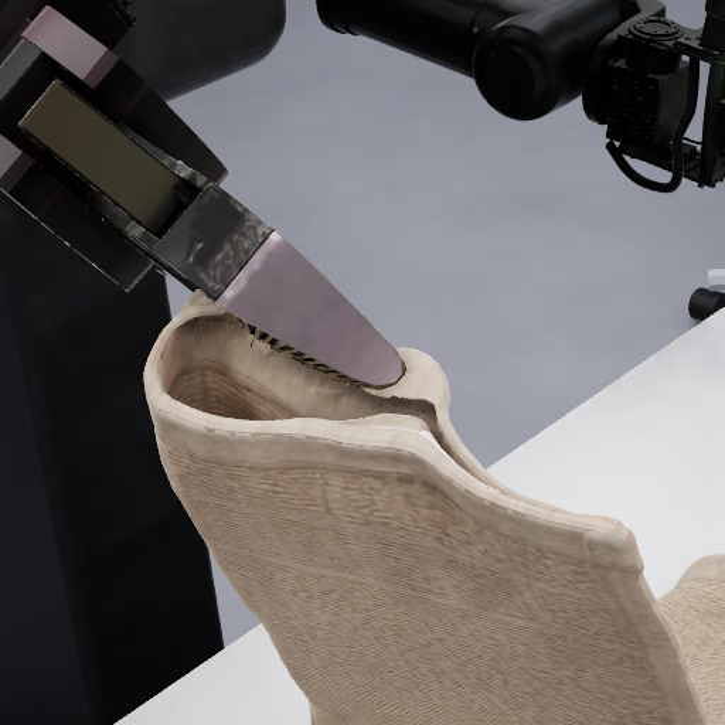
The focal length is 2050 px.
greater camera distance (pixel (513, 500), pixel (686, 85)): pixel (686, 85)
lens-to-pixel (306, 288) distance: 57.5 centimeters
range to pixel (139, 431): 164.4 centimeters
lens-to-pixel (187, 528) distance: 171.2 centimeters
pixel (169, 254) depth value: 59.1 centimeters
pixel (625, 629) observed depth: 57.7 centimeters
